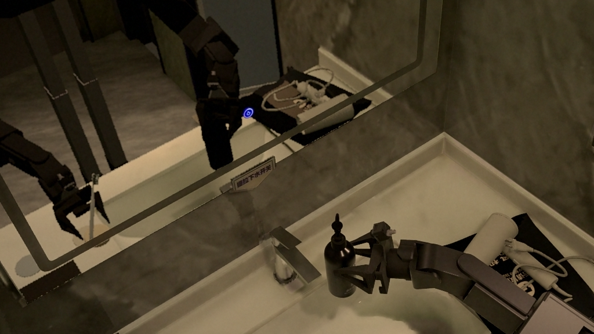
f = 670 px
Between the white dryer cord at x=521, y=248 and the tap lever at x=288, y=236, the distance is 1.7 feet.
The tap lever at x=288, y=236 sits 4.6 feet from the camera.
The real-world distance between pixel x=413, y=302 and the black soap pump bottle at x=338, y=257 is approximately 1.4 feet.
